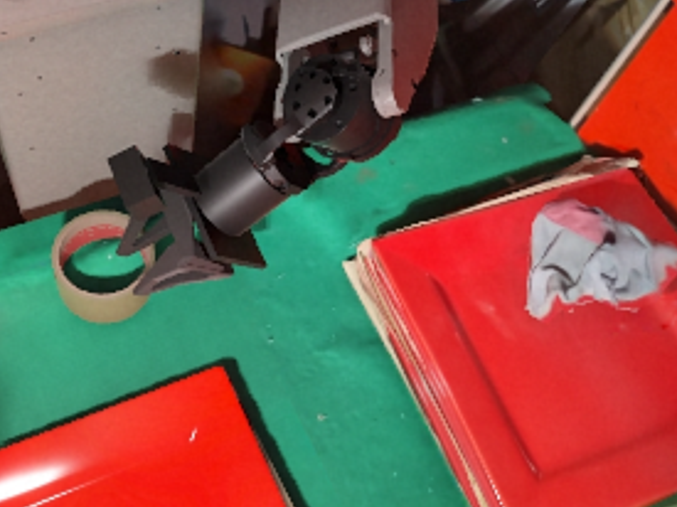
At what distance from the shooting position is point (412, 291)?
2.268 feet

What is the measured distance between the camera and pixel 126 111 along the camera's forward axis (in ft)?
2.33

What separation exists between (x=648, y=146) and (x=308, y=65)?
1.285 ft

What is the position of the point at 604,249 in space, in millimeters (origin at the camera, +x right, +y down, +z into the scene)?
(204, -3, 681)

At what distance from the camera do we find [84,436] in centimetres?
61.8

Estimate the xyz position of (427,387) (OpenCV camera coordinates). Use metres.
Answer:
(0.069, 0.109, 0.684)

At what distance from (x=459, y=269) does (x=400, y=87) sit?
22.0cm

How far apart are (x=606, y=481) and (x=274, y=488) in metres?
0.25

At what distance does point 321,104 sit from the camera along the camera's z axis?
0.54 metres

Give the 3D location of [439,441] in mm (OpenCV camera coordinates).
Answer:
(79, 153, 687)

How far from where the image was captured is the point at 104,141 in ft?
2.40

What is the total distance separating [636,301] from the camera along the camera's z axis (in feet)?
2.25

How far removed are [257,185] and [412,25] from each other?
0.516ft

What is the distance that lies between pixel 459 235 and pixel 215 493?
299 millimetres

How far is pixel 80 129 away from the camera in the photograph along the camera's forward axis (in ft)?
2.30

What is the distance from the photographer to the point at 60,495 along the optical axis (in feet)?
1.99

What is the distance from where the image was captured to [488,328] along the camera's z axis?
0.70 metres
